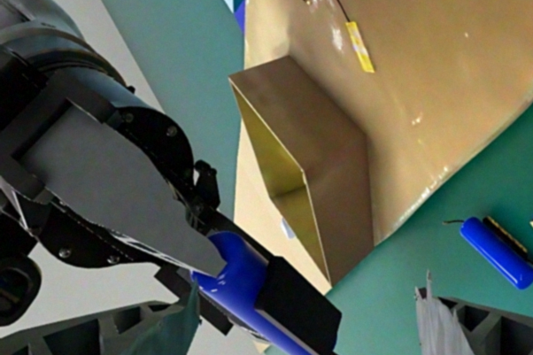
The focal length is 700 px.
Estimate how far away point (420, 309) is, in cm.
11.9
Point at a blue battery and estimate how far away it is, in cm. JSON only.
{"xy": [490, 242], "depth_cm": 50.3}
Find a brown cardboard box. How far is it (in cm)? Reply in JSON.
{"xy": [295, 104], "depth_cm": 64.5}
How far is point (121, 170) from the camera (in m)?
0.201
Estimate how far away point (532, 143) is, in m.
0.425
